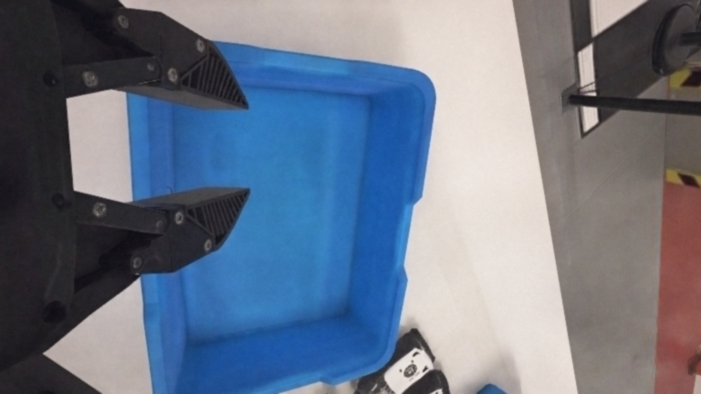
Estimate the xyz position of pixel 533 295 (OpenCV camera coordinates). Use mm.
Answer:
(329, 176, 628)

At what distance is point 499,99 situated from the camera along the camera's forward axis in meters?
0.448

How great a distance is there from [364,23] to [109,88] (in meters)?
0.295

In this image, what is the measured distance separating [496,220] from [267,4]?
0.415 m

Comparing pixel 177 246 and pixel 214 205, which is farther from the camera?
pixel 214 205

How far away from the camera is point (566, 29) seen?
4.855 feet

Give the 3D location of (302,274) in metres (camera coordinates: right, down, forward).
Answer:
(-0.055, 0.089, 0.401)

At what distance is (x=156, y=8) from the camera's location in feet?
0.885

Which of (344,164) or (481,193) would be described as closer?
(344,164)

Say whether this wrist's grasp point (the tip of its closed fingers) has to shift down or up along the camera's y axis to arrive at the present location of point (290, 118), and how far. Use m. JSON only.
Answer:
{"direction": "up", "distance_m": 0.050}

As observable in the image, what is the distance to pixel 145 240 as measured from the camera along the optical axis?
0.116 meters

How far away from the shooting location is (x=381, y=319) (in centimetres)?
39.1

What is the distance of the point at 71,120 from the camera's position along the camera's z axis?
269mm

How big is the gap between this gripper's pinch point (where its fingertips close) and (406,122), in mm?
186

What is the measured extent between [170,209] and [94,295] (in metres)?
0.035

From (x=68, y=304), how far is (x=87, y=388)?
104.1cm

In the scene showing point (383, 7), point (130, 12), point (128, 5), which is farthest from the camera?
point (383, 7)

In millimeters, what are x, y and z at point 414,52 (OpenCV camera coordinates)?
(69, -155, 376)

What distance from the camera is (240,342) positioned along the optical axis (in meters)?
0.380

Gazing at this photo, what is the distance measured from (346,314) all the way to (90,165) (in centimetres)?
31.1

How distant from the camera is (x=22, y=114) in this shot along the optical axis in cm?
6.3

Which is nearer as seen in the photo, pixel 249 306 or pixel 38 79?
pixel 38 79

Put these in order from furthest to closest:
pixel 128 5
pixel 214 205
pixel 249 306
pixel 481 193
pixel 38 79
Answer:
pixel 481 193 > pixel 249 306 > pixel 128 5 > pixel 214 205 > pixel 38 79

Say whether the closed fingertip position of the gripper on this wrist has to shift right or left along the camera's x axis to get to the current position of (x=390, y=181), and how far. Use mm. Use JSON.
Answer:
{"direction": "right", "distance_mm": 108}

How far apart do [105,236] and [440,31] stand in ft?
1.230

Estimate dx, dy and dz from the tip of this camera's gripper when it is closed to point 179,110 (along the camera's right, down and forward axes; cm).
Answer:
(-7.8, -4.6, 10.2)

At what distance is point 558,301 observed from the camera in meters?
0.673
